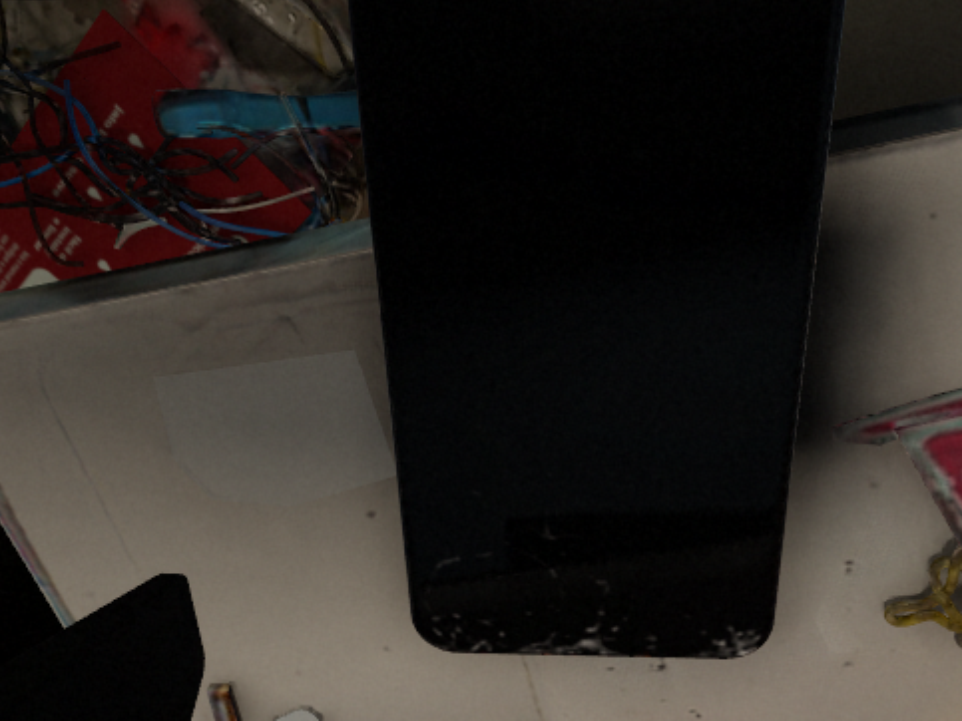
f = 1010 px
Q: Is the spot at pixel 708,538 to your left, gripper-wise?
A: No
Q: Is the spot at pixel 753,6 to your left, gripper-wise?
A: No
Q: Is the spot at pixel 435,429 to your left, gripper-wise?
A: Yes
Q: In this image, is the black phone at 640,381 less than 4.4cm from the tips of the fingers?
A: No
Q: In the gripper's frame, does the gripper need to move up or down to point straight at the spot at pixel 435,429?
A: Down
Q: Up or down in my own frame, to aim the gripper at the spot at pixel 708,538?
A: Down
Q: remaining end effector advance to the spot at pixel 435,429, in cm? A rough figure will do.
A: 7cm
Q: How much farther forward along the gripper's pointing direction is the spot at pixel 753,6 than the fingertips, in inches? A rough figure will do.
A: 3in
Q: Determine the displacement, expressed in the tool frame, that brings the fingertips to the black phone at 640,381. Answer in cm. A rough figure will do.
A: 1cm right; 1cm down; 7cm forward
